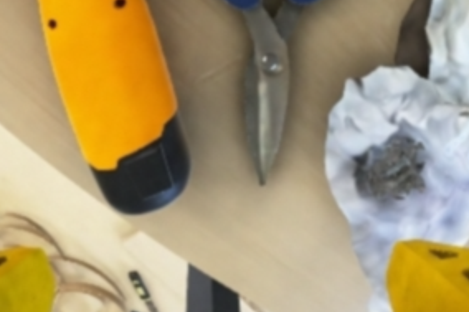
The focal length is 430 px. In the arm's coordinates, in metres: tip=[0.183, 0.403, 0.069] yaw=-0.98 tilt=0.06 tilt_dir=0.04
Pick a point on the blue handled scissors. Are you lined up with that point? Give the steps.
Blue handled scissors: pixel (266, 30)
Where the gripper would land: (211, 76)
Gap right in the image ≈ 0.028 m
Gap up in the image ≈ 0.026 m
Image right, in the arm's axes = (cos(yaw), sin(yaw)) = (cos(-0.98), sin(-0.98)) = (0.557, -0.830)
Image up, in the arm's axes = (-sin(yaw), cos(yaw)) = (0.830, 0.557)
Move = gap right · image right + gap up · image up = 0.028 · (0.557, -0.830) + 0.026 · (0.830, 0.557) = (0.037, -0.009) m
Target = tip + move = (0.183, 0.403) + (0.037, -0.009) = (0.220, 0.394) m
Length of the move = √(0.037² + (-0.009)²) = 0.038 m
Lined up (within 0.02 m)? 0.038 ≥ 0.02, so no
